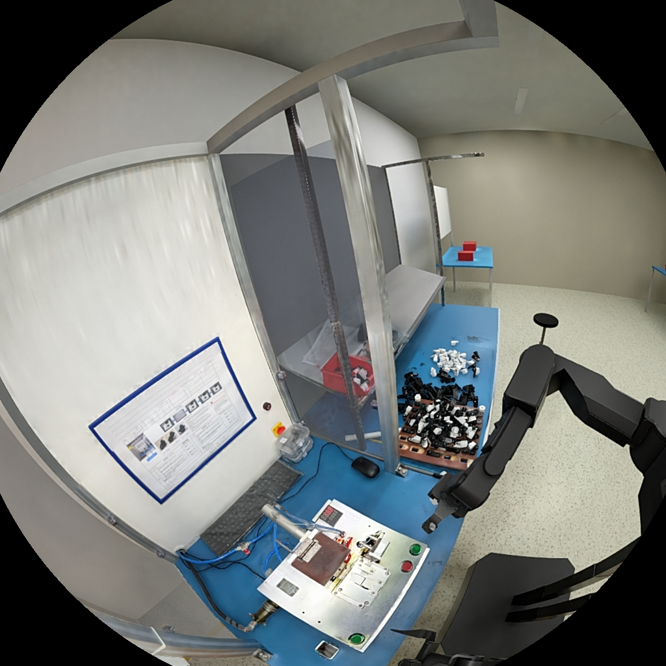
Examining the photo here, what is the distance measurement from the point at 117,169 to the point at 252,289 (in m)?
0.551

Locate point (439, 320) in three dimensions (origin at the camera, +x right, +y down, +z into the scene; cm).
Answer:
(77.2, -8.7, 173.9)

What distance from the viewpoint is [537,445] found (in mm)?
1430

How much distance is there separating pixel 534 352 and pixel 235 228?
33.99 inches

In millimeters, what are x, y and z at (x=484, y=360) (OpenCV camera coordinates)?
(830, 152, 1224)

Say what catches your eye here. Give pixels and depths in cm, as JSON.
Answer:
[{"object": "round cable connector", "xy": [267, 611], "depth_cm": 35.2}, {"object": "brown parts tray", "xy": [436, 462], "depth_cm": 74.9}, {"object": "silver metal test jig", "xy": [361, 611], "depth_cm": 32.2}, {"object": "black computer keyboard", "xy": [222, 544], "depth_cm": 59.1}]

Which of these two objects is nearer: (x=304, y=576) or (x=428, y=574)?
(x=304, y=576)

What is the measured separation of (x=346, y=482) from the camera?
801mm

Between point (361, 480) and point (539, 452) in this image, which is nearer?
point (361, 480)

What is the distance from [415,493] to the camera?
27.51 inches

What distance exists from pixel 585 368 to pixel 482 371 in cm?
83.8

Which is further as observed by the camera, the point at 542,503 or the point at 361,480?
the point at 542,503

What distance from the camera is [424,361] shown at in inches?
53.24

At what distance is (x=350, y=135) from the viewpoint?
14.25 inches

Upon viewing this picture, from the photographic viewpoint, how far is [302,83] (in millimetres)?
333

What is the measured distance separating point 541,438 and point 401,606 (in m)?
1.887

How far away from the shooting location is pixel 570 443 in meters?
1.286

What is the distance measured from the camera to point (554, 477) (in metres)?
1.130
